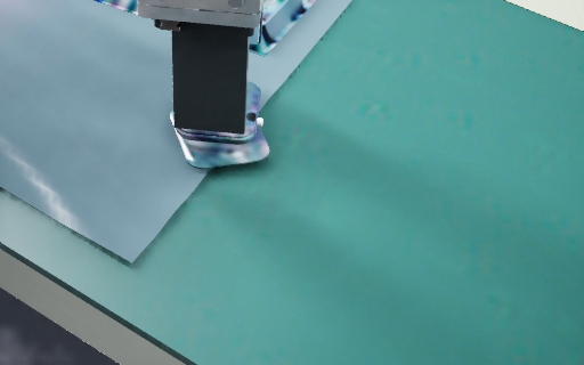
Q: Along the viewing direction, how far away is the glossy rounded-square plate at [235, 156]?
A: Its depth is about 50.0 centimeters.
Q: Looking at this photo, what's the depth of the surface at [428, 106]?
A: 54.6 centimeters from the camera.
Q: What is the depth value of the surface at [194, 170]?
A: The surface at [194, 170] sits about 49.5 centimeters away.
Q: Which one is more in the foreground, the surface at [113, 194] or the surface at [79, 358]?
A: The surface at [113, 194] is nearer the lens.
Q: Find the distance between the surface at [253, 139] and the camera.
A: It's roughly 51.0 centimeters from the lens.
